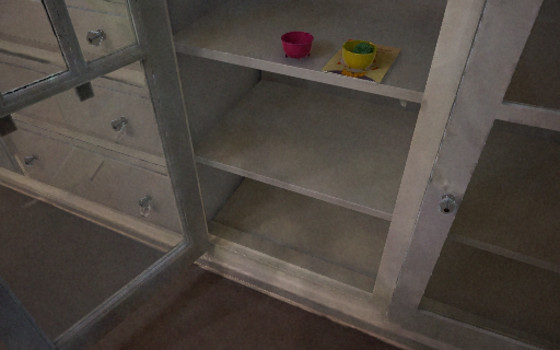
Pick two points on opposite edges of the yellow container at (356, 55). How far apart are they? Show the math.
Real span ~ 5.4 cm
Opposite edges: (342, 55), (375, 55)
Apparent span = 375 - 342 = 33 px
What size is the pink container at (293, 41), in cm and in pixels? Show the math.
Real span ~ 5.2 cm
Opposite edges: (282, 46), (311, 46)
Apparent span = 311 - 282 = 29 px
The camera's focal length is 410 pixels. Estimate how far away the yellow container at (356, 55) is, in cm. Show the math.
Distance = focal length * real span / apparent span = 410 * 5.4 / 33 = 67.1 cm
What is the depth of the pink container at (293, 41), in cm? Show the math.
Distance = focal length * real span / apparent span = 410 * 5.2 / 29 = 73.5 cm
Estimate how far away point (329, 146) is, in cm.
101.3
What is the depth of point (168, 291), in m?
1.153
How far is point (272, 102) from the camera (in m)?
1.170
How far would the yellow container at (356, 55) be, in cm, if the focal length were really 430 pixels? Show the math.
Distance = focal length * real span / apparent span = 430 * 5.4 / 33 = 70.4 cm
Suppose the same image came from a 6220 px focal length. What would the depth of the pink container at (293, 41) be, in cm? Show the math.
Distance = focal length * real span / apparent span = 6220 * 5.2 / 29 = 1115.3 cm
